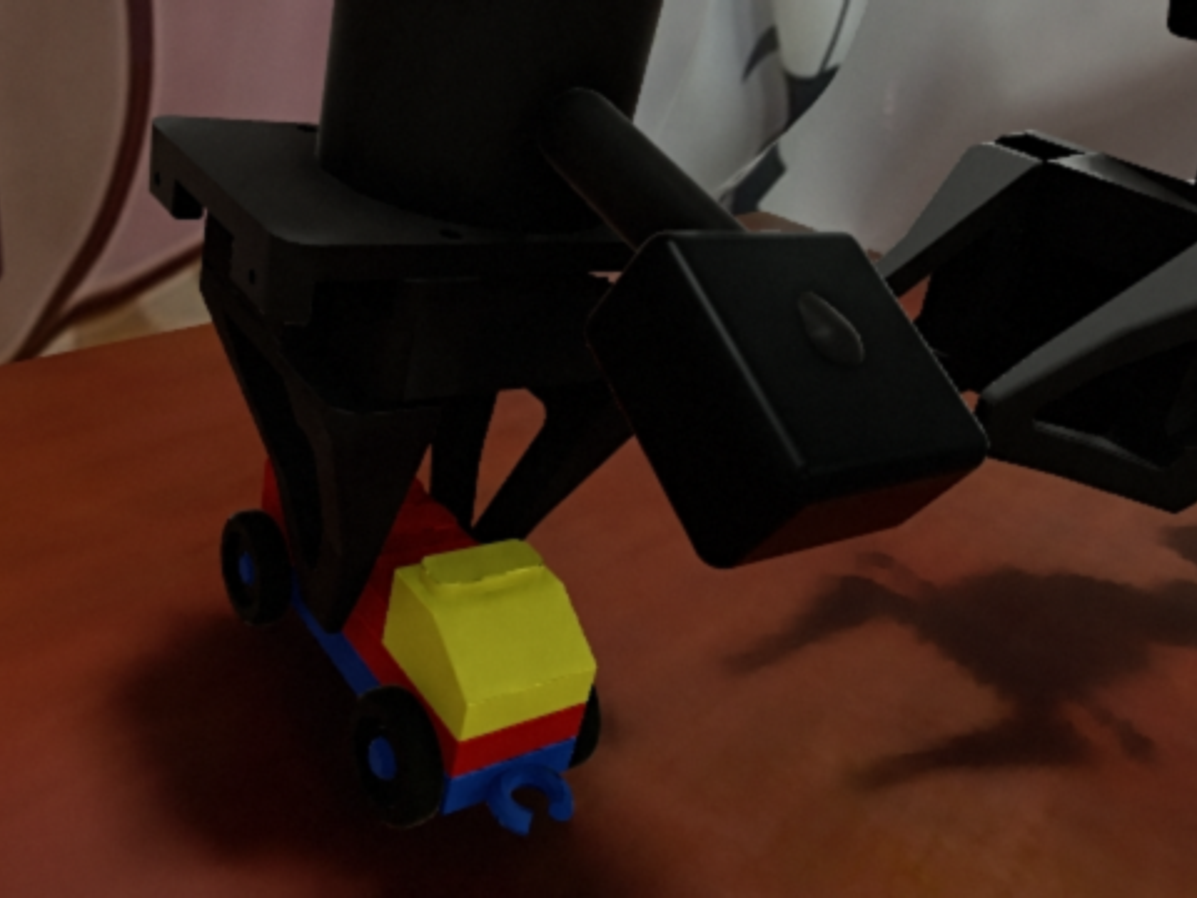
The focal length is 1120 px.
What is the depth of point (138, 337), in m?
0.429
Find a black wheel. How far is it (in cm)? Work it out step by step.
Pixel: (420, 786)
Edge pixels: (378, 686), (413, 825)
Apparent span = √((413 − 378)² + (825 − 686)²) = 143 px
Actual span ≈ 2.7 cm
Depth = focal length × actual span ÷ apparent span = 1120 × 2.7 ÷ 143 = 21.1 cm
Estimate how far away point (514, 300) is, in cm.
19.5
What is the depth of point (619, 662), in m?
0.313
